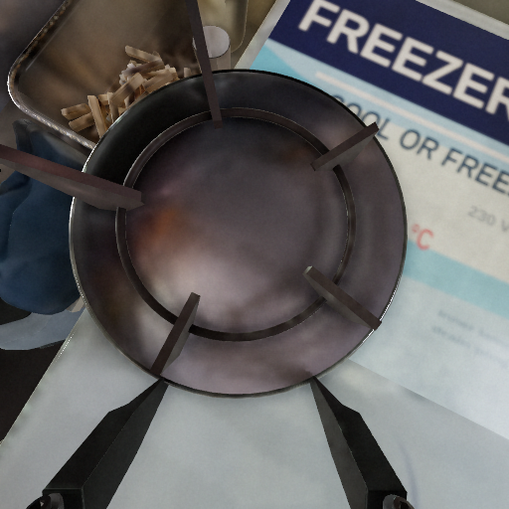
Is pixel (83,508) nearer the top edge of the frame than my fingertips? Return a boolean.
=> false
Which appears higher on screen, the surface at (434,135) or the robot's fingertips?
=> the surface at (434,135)
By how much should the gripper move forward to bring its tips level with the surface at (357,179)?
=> 0.015 meters
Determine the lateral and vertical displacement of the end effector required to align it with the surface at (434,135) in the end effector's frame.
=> right 0.150 meters and up 0.168 meters
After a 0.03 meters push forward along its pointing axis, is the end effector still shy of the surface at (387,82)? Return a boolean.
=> true
